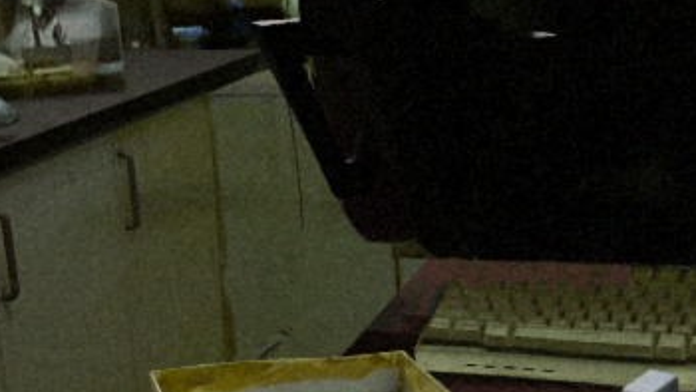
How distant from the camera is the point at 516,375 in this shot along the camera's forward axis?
3.194 ft

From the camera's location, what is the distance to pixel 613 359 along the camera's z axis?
97.2cm

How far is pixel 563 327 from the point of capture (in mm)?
1005

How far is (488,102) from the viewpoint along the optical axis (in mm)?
417

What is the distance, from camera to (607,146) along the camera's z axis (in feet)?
3.470

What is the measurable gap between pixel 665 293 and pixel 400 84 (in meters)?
0.730

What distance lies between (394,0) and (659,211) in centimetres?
63.6

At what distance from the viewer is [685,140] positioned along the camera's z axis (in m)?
1.039

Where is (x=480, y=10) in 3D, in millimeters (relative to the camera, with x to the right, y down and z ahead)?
(114, -159, 1059)

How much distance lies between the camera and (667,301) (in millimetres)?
1044

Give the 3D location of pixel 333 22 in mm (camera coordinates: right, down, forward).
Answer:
(-5, -58, 411)

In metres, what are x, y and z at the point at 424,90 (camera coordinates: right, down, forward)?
(0.068, -0.093, 1.088)

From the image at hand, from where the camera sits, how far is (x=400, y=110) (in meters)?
0.394

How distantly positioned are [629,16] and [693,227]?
18.8 cm

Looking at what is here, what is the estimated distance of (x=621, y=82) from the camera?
1042mm
